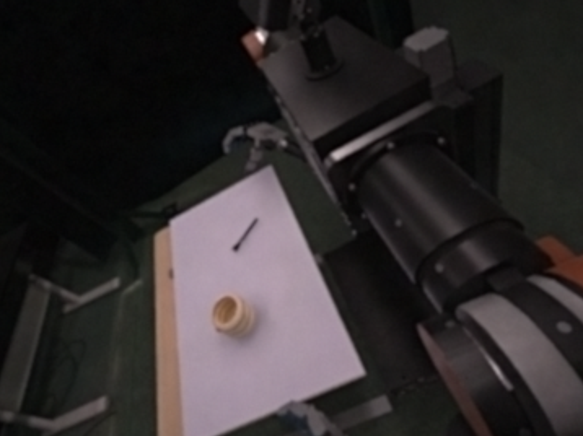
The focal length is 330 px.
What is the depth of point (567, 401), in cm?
25.4
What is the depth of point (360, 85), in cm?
50.2
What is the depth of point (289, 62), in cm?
64.6
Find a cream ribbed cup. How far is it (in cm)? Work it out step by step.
Position in the image: (236, 319)
Edge pixels: (213, 306), (253, 326)
Span in the image = sqrt((253 - 213)^2 + (326 - 306)^2) = 45 px
True span: about 12.9 cm
Distance = focal length * true span / span in the image = 330 * 12.9 / 45 = 94.6 cm
